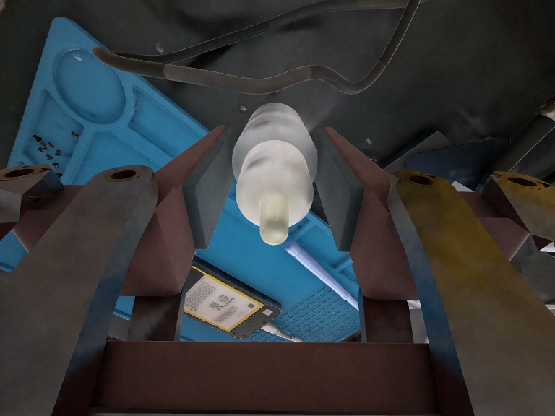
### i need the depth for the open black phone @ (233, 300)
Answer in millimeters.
about 235mm

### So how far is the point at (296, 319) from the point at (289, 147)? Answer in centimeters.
about 24.1cm

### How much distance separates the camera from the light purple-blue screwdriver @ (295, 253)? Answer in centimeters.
about 19.4cm

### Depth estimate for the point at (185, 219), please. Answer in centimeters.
about 5.4cm

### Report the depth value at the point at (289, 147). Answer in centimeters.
about 8.0cm

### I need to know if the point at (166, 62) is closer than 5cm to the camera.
nope

